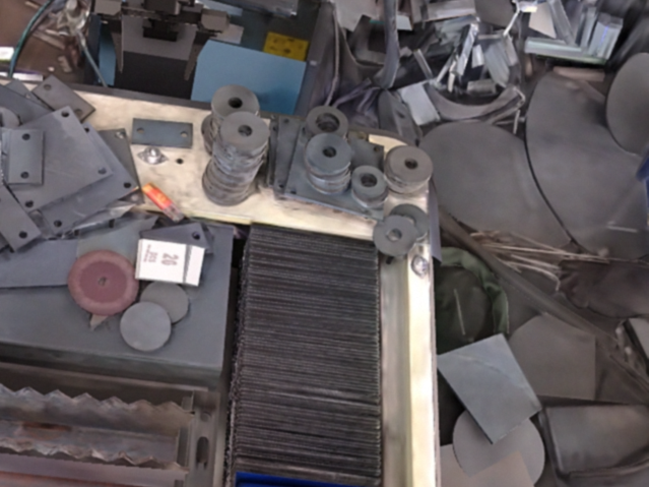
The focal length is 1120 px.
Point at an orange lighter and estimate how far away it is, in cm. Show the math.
Location: (171, 211)
Opposite edges: (145, 185), (180, 220)
Size in pixels = sqrt((180 - 145)^2 + (220 - 185)^2) = 49 px
Physical size: about 8.0 cm
Distance from the camera = focal length * physical size / size in pixels = 1120 * 8.0 / 49 = 182.9 cm
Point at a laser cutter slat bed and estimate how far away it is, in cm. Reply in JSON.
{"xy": [90, 413], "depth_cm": 162.8}
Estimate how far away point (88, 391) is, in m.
1.682
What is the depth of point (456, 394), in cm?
251.9
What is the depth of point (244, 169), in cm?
170.9
